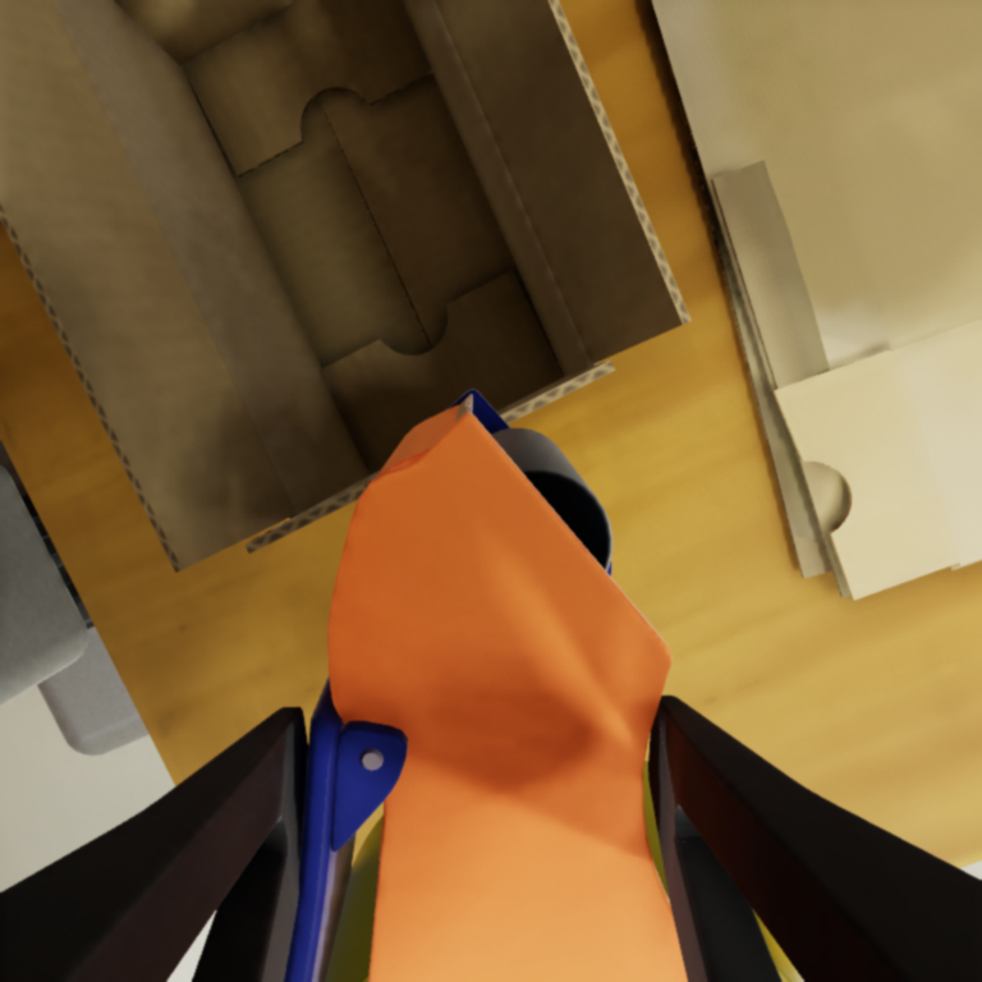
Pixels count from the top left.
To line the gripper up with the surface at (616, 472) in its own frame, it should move 64 mm to the right and 63 mm down.
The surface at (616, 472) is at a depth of 370 mm.
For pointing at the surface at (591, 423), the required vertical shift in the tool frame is down.
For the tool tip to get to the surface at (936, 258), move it 195 mm to the right, 30 mm up and 258 mm forward.
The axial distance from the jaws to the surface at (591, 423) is 259 mm.
